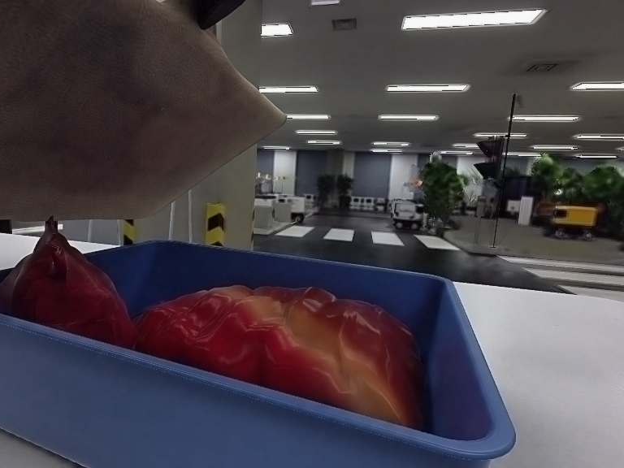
lens-to-pixel [133, 338] distance (inches) = 9
pixel [175, 109] camera range (inches) = 9
viewer distance to pixel [62, 216] (inches) = 11
pixel [501, 379] depth (inches) = 11
proximity winner pixel [46, 324] vs pixel [111, 289] = pixel [46, 324]
depth to pixel [444, 460] (inches) = 4
Euclidean pixel [111, 289]–pixel [46, 324] (inches) = 2
